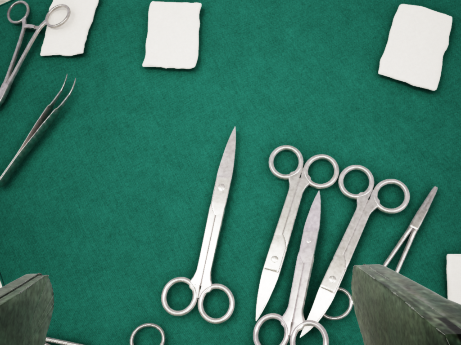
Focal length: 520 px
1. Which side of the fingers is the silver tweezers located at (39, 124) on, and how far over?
left: 14.8 cm
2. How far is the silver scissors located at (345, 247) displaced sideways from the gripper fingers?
right: 9.6 cm
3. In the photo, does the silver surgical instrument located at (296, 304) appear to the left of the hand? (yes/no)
no
